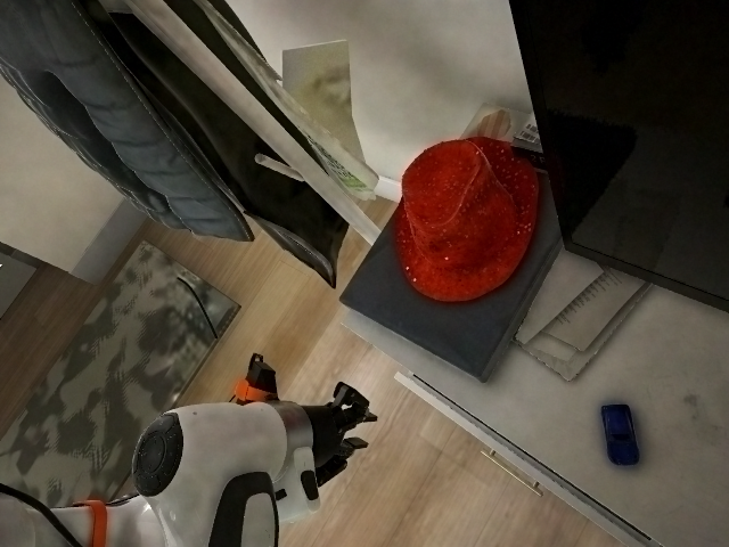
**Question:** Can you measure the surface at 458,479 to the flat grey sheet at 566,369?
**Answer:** 0.705 m

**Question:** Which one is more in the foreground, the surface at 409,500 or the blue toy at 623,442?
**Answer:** the blue toy at 623,442

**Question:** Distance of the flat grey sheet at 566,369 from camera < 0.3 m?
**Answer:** no

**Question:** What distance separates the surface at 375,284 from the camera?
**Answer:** 0.784 m

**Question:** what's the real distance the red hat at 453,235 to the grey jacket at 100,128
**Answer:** 0.500 m

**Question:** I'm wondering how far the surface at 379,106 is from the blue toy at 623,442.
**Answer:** 0.873 m

